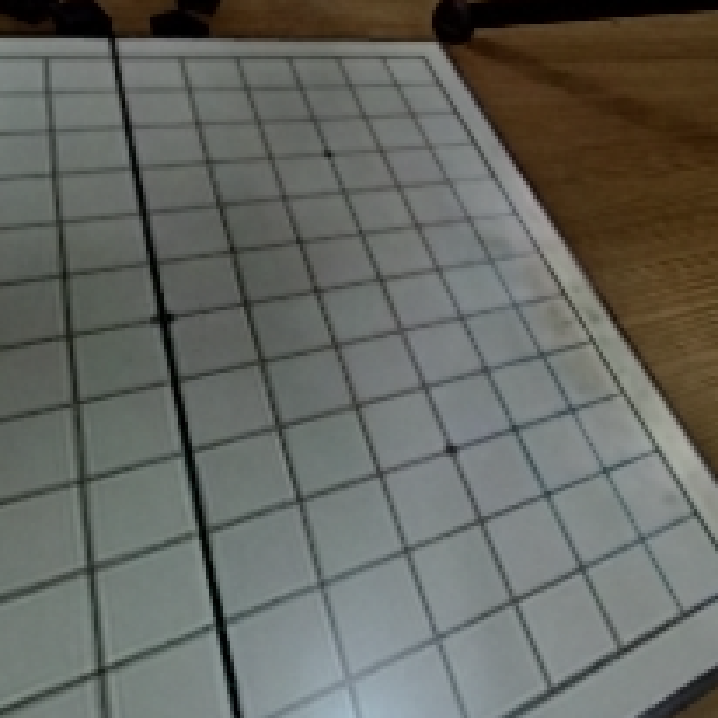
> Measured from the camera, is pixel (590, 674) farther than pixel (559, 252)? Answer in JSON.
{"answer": false}
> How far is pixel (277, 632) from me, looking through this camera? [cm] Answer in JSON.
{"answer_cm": 10.5}
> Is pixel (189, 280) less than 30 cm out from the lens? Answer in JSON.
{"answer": true}
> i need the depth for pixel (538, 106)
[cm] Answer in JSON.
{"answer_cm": 20.8}
